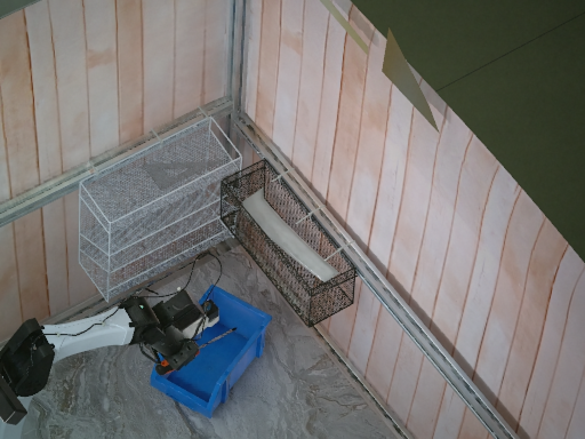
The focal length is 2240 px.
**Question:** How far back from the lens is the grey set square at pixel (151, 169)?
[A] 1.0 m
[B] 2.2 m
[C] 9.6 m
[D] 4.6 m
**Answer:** [D]

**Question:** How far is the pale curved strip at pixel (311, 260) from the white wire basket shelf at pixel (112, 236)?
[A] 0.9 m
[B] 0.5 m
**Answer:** [B]

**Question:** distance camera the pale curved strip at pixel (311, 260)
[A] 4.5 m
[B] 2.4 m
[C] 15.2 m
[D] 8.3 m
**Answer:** [A]

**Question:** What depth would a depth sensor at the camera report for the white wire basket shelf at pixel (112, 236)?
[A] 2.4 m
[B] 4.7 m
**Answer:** [B]

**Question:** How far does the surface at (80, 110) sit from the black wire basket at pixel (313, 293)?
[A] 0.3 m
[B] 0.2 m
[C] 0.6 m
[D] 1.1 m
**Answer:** [C]

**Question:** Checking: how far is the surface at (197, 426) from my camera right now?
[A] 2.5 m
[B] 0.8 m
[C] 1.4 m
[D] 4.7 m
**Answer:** [D]

